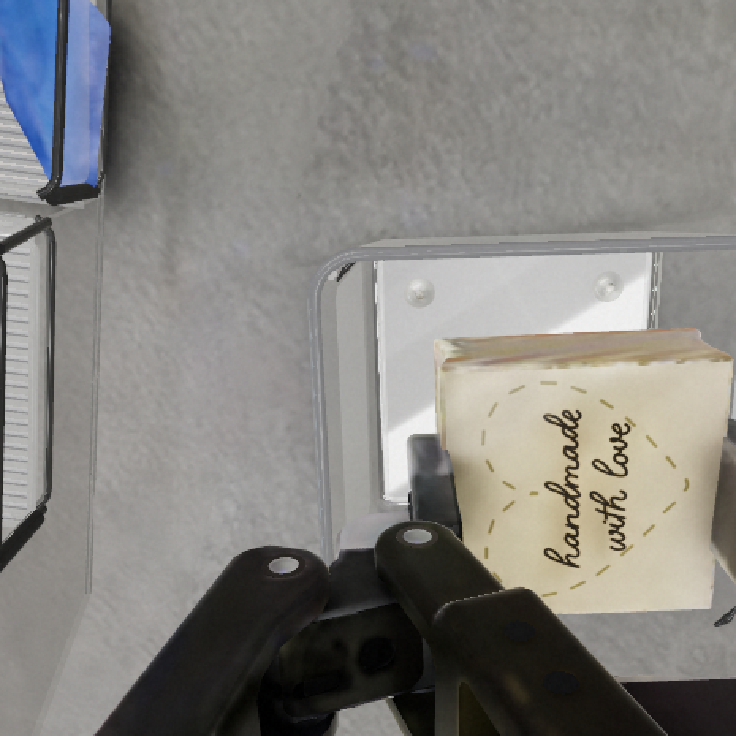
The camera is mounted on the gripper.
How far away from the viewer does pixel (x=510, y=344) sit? About 0.16 metres
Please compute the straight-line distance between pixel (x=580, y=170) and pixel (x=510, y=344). About 0.09 metres
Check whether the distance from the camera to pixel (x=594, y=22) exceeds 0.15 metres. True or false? True
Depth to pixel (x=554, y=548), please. About 0.16 metres
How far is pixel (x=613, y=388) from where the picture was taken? About 0.15 metres
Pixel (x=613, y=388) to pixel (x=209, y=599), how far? About 0.08 metres
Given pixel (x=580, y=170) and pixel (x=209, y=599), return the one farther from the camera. Pixel (x=580, y=170)
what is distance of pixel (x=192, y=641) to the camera About 0.10 metres
